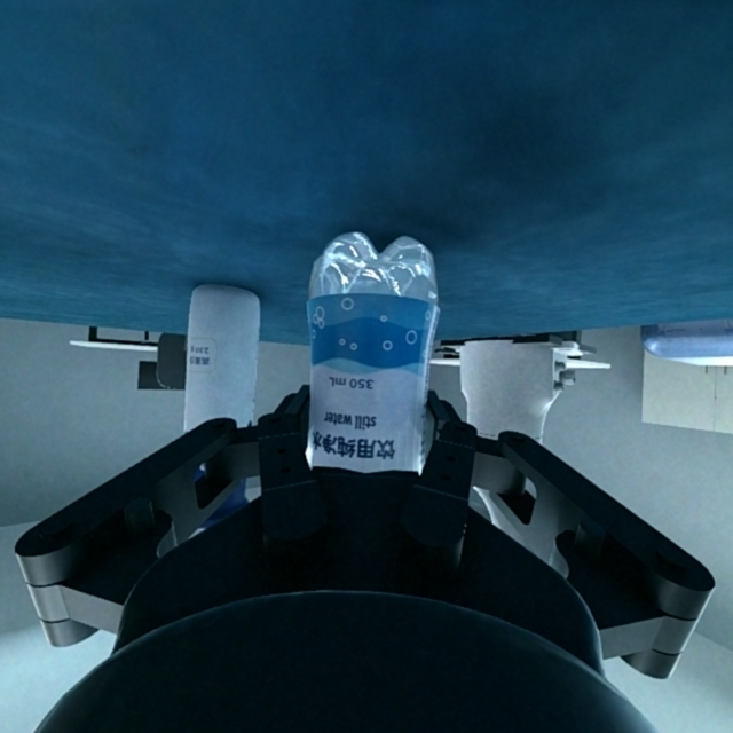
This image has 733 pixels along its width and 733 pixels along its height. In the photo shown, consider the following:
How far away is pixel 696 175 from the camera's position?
8.2 cm

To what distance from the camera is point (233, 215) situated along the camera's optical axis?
0.117m

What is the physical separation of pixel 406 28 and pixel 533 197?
6.4cm

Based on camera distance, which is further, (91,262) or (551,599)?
(91,262)

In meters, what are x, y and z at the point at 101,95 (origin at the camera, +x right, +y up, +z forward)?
(-0.057, 0.059, 0.066)

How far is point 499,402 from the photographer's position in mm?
445

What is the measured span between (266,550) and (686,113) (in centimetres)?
12.1

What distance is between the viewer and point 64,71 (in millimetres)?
61

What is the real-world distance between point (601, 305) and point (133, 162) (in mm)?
275

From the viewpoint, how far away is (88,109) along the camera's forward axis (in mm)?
70

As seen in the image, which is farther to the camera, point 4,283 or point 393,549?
point 4,283

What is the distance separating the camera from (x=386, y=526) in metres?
0.068

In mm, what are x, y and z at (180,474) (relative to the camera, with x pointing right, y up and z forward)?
(-51, -30, 84)

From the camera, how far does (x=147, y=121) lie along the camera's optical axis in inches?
2.87

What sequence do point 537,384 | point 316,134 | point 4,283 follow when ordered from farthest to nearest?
point 537,384
point 4,283
point 316,134

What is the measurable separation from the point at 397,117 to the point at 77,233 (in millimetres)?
158

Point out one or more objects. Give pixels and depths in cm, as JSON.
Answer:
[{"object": "clear water bottle", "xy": [370, 397], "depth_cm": 11.9}]

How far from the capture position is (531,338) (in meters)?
0.408
